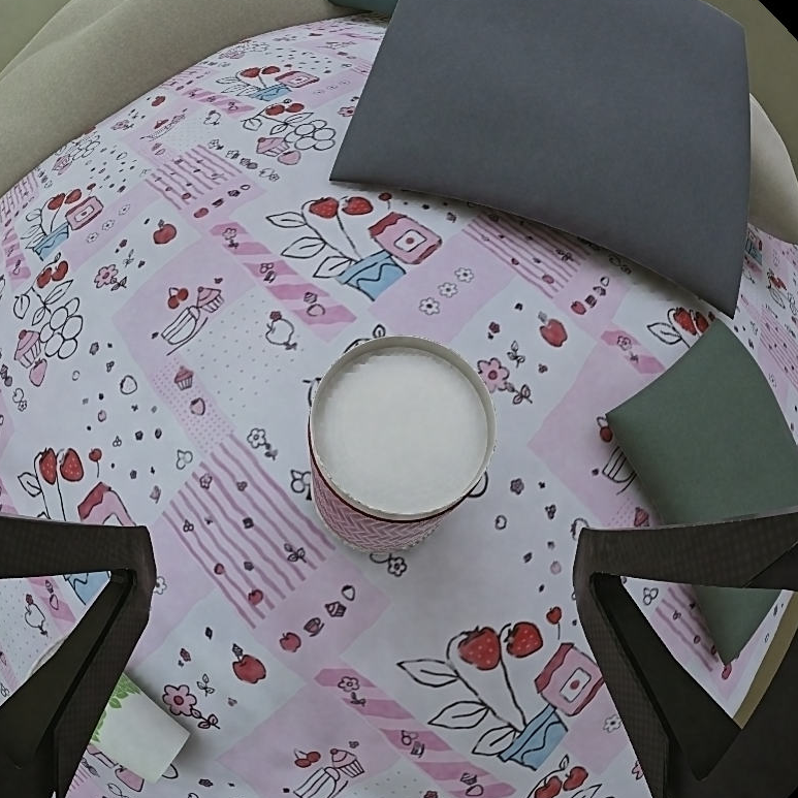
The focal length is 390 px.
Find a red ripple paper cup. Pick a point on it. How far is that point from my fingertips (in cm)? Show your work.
Where the fingertips would meet: pixel (358, 570), depth ≈ 7.6 cm
Red ripple paper cup: pixel (426, 437), depth ≈ 12.4 cm
Ahead = object depth - fingertip depth = 12.4 - 7.6 = 4.8 cm
Right of the fingertips ≈ 2.1 cm
Down from the fingertips ≈ -2.5 cm
Distance = sqrt(ahead^2 + right^2 + down^2) = sqrt(4.8^2 + 2.1^2 + (-2.5)^2) = 5.8 cm
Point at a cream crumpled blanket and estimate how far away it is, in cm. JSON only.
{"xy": [211, 4], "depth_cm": 38.0}
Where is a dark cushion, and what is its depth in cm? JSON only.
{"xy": [565, 33], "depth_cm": 20.8}
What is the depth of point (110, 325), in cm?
28.4
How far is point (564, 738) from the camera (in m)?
0.19
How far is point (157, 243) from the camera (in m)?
0.30
